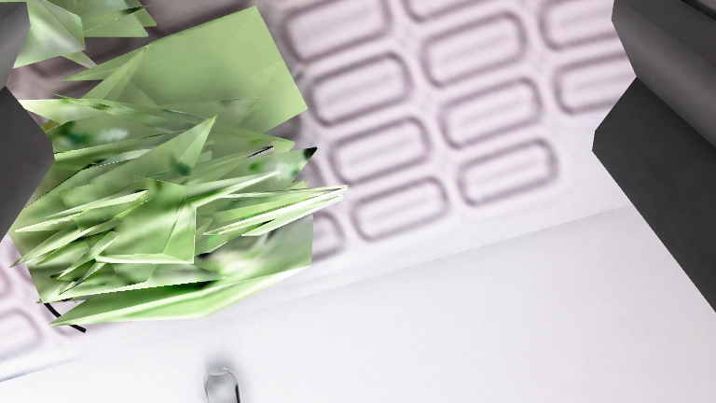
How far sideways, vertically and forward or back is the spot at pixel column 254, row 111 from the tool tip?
Shift 13mm to the left, 21mm down and 34mm forward.
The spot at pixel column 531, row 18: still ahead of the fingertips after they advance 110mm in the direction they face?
nope
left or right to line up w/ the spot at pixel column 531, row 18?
Right for the spot at pixel column 531, row 18.
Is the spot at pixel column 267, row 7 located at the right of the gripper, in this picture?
nope
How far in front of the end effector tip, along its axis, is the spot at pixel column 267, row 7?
Something like 48mm.
